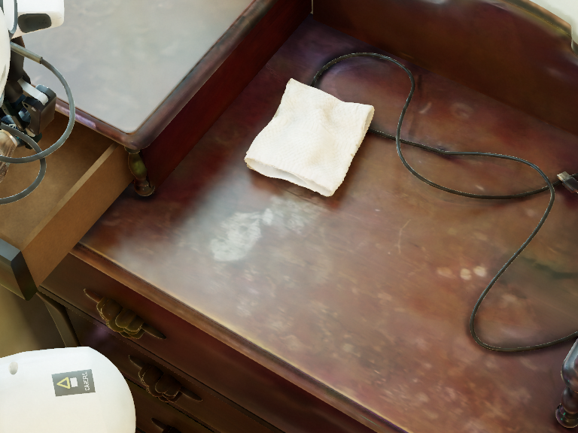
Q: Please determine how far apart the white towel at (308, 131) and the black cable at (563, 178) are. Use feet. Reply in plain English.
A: As the crow flies, the white towel at (308, 131) to the black cable at (563, 178) is 1.0 ft.
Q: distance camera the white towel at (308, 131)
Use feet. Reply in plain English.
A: Relative to the camera, the white towel at (308, 131) sits at a depth of 4.6 ft.
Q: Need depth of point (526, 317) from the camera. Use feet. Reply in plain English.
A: Measured from the camera, point (526, 317) is 4.2 ft away.
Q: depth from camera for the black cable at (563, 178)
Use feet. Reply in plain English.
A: The black cable at (563, 178) sits 4.5 ft from the camera.
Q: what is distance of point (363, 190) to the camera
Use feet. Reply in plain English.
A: From the lens, point (363, 190) is about 4.5 ft away.
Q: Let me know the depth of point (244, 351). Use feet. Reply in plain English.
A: Relative to the camera, point (244, 351) sits at a depth of 4.2 ft.
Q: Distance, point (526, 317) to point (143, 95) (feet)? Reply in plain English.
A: Straight-line distance, point (526, 317) to point (143, 95): 1.6 ft.
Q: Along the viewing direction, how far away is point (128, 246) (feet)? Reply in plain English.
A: The camera is separated from point (128, 246) by 4.4 ft.
